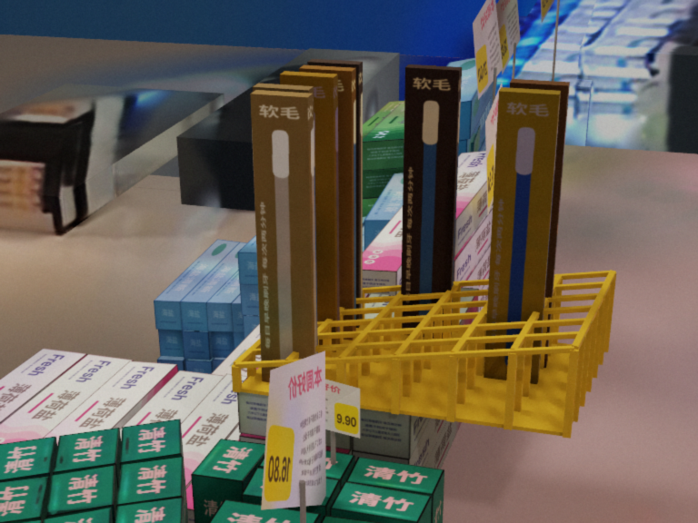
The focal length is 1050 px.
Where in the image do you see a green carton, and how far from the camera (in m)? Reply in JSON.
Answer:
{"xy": [153, 445], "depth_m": 0.808}

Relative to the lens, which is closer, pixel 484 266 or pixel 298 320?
pixel 298 320

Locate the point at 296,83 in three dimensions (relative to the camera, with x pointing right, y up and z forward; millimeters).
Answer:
(-39, 133, 788)

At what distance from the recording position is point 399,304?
879 mm

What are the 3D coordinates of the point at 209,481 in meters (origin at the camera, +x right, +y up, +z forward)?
(-0.102, -0.162, 0.770)

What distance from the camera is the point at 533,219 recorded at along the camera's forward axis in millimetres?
767

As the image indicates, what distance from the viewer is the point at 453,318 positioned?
32.23 inches

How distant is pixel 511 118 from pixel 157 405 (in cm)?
48.7

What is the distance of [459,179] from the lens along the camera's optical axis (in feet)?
3.51

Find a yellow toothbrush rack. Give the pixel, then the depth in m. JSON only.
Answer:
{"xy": [381, 375], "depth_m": 0.832}

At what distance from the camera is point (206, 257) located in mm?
1583

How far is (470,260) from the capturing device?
3.387 ft

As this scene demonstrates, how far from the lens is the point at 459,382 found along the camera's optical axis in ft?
2.57

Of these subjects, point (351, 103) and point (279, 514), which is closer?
point (279, 514)

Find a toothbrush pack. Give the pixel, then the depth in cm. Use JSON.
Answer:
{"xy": [423, 84], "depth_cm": 81.0}

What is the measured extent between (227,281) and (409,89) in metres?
0.74

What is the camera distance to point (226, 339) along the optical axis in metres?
1.46

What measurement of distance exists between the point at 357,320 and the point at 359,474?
0.13 meters

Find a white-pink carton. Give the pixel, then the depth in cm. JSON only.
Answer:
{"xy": [46, 402], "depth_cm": 104.5}

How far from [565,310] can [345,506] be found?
0.724ft

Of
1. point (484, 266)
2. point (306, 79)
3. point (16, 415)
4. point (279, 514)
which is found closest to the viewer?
point (279, 514)
